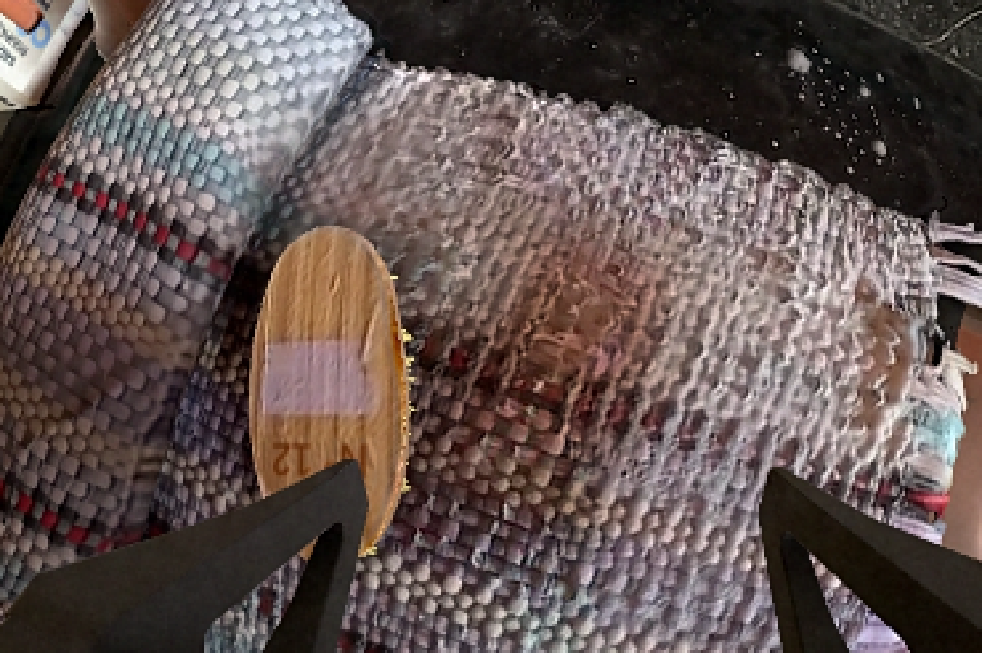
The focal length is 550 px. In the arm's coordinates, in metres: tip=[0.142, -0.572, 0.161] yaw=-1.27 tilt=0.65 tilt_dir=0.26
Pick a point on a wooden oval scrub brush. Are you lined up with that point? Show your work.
Wooden oval scrub brush: pixel (317, 288)
Going straight down, the gripper lands at: (559, 472)
Gap right in the image: about -0.091 m
Gap up in the image: about 0.063 m
Image right, in the arm's axes = (cos(yaw), sin(yaw)) = (cos(-1.27), sin(-1.27)) = (0.296, -0.955)
Image up, in the arm's axes = (-sin(yaw), cos(yaw)) = (0.955, 0.296)
Move = gap right * image right + gap up * image up = -0.091 * (0.296, -0.955) + 0.063 * (0.955, 0.296) = (0.033, 0.106) m
Target = tip + move = (0.142, -0.572) + (0.033, 0.106) = (0.175, -0.466) m
Length of the move = sqrt(0.033^2 + 0.106^2) = 0.111 m
Lined up (within 0.02 m)? 0.111 >= 0.02, so no
